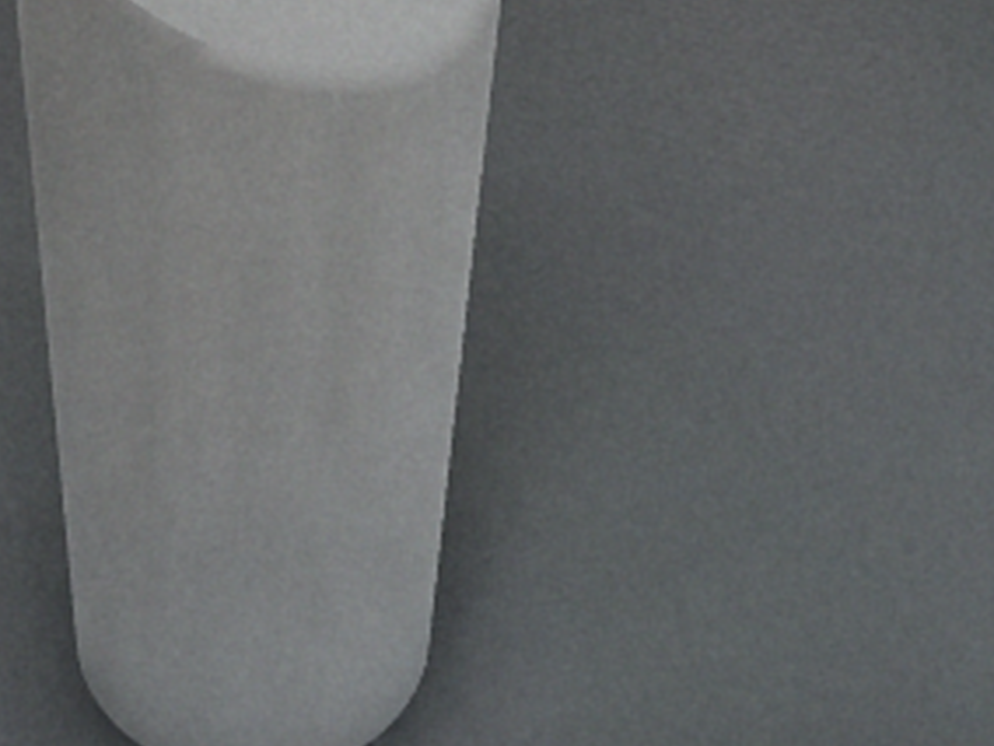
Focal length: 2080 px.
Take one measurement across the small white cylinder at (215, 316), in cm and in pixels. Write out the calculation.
True span ≈ 3.2 cm
Endpoints: (45, 316), (464, 316)
Apparent span = 464 - 45 = 419 px
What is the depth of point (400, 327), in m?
0.154
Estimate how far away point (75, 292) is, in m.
0.154
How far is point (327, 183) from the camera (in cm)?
14.0
